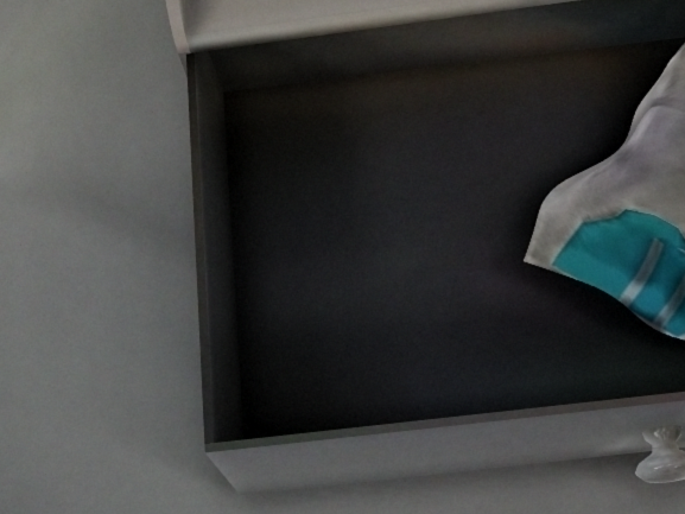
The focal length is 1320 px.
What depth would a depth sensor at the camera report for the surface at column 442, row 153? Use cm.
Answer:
42.1
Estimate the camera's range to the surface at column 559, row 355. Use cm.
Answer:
39.4
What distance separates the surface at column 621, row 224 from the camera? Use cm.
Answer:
38.3
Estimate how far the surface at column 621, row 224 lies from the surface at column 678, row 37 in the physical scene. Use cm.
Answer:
8.2
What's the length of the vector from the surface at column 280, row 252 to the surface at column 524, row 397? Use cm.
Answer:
8.8
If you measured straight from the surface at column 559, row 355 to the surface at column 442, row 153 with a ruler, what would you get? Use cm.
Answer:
7.6
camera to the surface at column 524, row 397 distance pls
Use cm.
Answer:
39.0
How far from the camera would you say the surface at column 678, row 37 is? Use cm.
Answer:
42.8
